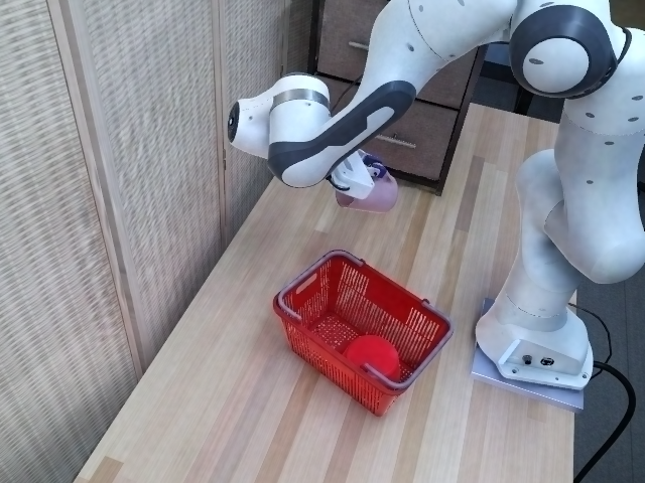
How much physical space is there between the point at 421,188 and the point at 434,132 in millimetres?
177

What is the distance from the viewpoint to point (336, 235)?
136.0 centimetres

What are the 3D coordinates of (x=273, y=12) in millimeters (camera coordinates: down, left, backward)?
(-534, 114, -1364)

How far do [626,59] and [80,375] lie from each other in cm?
91.5

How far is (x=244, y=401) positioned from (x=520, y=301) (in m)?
0.514

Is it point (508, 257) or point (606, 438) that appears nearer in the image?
point (508, 257)

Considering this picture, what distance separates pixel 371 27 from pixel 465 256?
55.1cm

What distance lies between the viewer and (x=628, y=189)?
80.7 cm

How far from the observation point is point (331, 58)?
1.350m

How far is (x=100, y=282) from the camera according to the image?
900 millimetres

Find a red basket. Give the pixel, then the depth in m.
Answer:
(387, 299), 1.093 m

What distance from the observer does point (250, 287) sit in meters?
1.227

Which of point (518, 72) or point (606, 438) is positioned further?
point (606, 438)

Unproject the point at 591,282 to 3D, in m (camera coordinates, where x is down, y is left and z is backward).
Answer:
(0.169, -1.111, -2.424)

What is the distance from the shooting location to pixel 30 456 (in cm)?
95.6

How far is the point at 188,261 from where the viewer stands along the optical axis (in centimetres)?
121.9

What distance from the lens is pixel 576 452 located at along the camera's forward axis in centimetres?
187.2

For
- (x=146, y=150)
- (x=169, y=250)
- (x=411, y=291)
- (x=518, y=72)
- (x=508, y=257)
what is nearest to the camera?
(x=518, y=72)
